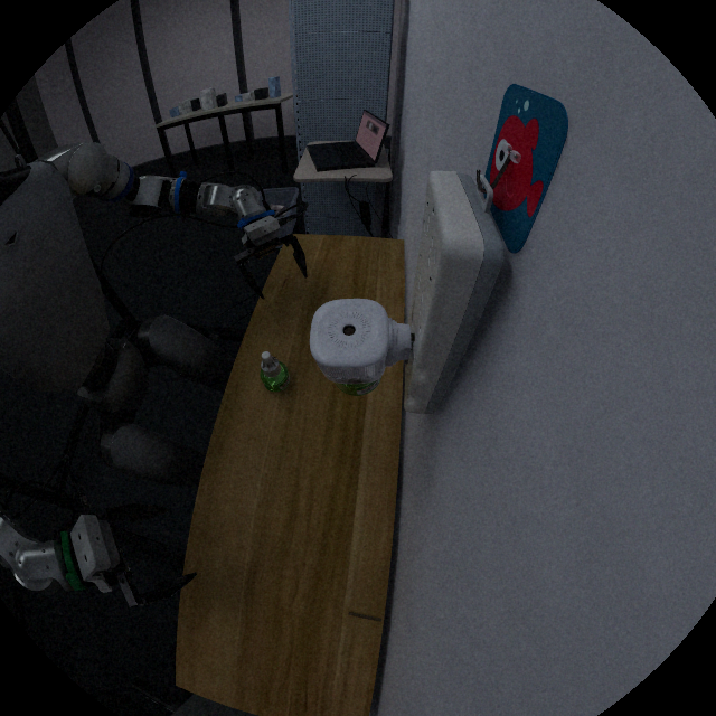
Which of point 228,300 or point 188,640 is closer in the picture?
point 188,640

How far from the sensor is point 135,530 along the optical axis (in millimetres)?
828

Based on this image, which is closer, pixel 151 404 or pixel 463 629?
pixel 463 629

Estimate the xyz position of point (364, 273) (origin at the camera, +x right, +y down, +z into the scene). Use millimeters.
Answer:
(13, -180, 614)

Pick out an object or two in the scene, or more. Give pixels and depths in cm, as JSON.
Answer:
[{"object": "white mosquito repellent heater", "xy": [394, 340], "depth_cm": 20.2}, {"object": "white power strip", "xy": [451, 320], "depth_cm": 14.4}]

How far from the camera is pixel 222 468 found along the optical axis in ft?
1.294

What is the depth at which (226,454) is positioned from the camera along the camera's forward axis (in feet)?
1.332

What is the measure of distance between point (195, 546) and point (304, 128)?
1.495m

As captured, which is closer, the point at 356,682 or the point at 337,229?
the point at 356,682

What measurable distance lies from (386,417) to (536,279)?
372 millimetres

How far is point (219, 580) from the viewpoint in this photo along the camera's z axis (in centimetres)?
30.4

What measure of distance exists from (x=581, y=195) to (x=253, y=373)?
0.492 metres

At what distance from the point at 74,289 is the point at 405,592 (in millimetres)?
529

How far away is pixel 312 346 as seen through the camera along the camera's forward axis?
0.199 meters

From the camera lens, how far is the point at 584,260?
0.218 ft

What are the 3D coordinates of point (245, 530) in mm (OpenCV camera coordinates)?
(-158, 243, 348)

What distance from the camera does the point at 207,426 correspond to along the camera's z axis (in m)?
1.097

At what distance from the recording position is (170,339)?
501 mm
